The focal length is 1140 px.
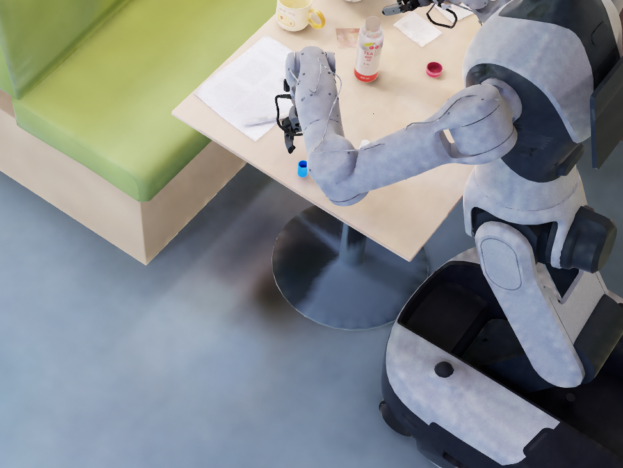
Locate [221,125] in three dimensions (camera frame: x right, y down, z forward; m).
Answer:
(-0.218, -0.264, 2.769)

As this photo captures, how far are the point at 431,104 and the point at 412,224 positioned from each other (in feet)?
1.259

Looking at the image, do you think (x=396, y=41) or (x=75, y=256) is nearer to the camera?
(x=396, y=41)

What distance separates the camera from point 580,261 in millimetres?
2484

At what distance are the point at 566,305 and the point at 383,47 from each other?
32.71 inches

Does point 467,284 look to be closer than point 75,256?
Yes

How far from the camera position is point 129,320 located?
3.281m

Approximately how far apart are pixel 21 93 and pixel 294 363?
3.505 feet

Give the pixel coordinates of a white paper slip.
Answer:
(415, 33)

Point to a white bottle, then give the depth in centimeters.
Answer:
[364, 53], 280.1 centimeters

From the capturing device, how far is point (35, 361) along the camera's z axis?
10.447 ft

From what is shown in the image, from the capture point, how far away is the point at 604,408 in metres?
2.952

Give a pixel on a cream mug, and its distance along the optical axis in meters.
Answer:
(300, 1), 2.991 meters

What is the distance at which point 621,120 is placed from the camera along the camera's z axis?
2.204 m

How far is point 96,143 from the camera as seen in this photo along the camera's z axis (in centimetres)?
307.4

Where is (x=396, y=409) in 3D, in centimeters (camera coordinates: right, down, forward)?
(21.9, 45.5, 295.1)

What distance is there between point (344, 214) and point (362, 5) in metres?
0.704

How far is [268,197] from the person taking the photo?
3578 millimetres

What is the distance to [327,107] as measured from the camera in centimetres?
229.4

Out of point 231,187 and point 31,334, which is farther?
point 231,187
